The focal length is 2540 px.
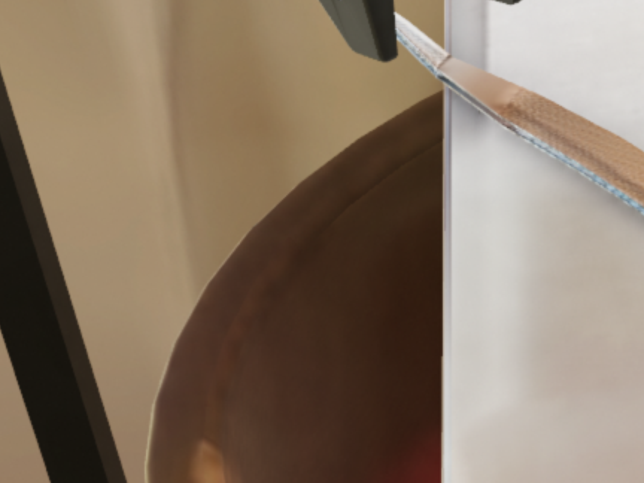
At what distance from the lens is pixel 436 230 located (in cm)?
134.9

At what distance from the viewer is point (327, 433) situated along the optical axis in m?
1.32

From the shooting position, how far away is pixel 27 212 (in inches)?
57.74

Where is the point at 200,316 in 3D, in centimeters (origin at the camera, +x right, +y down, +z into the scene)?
(-5.9, 3.6, 122.9)

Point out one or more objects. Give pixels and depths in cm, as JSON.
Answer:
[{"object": "narrow tan strip", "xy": [552, 137], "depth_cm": 52.8}]

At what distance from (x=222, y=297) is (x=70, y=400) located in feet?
1.07

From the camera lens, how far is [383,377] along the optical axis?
4.454ft

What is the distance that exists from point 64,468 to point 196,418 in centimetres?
42.3

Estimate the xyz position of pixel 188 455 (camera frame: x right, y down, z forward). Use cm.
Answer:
(-6.0, 9.6, 114.7)

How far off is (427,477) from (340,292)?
0.16 m

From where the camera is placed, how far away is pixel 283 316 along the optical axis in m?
1.26

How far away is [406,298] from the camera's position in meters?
1.35

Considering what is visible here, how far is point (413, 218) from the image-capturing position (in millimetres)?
1335

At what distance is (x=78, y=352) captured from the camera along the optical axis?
1.54 metres
